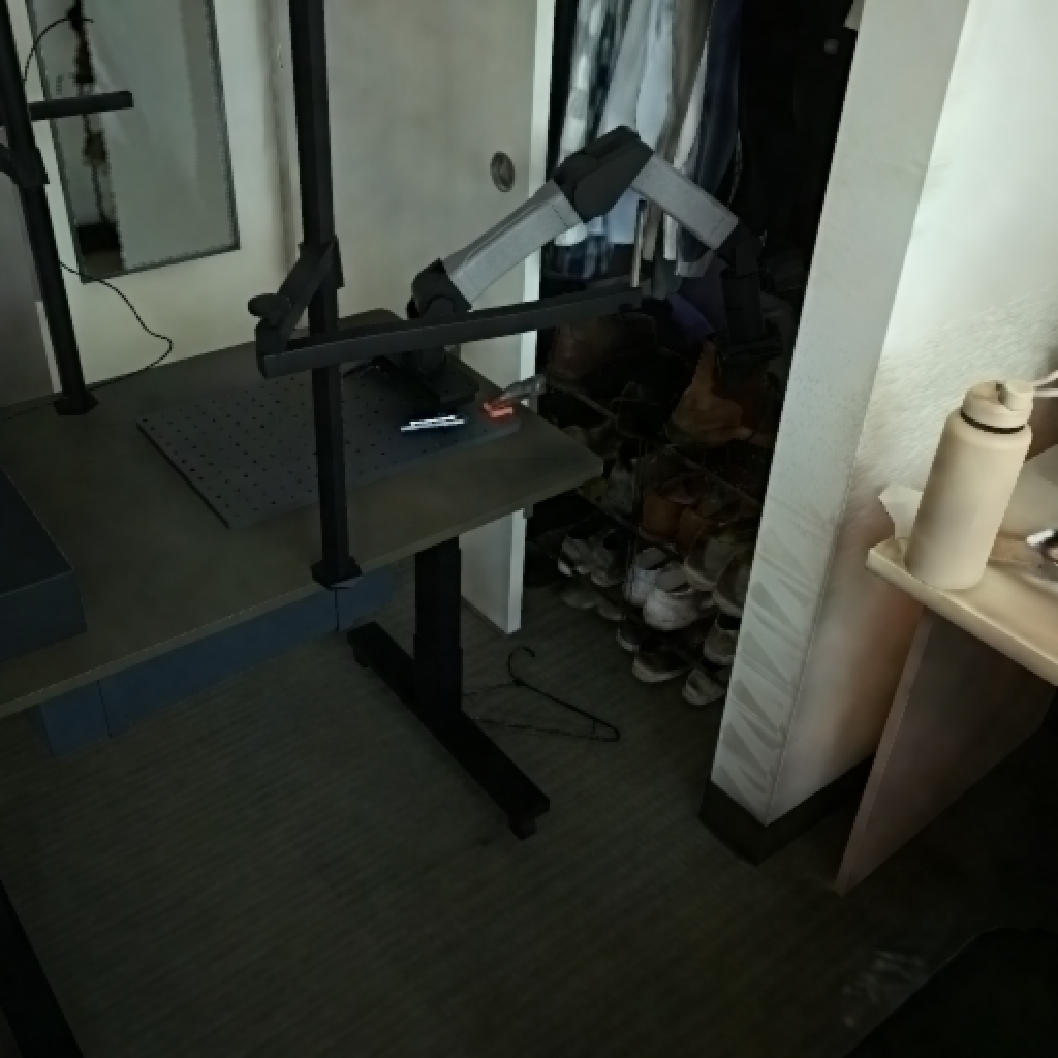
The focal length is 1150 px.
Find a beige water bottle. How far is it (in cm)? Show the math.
Location: (955, 550)
Edge pixels: (936, 453), (1014, 486)
Size in the image = sqrt((1014 - 936)**2 + (486 - 453)**2) = 85 px
Real size ~ 9.1 cm
Depth = focal length * real size / size in the image = 1150 * 9.1 / 85 = 123.1 cm
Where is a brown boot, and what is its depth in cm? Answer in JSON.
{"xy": [693, 422], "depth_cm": 185.6}
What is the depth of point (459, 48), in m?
1.869
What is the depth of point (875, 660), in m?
1.849
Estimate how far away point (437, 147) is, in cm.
201.0
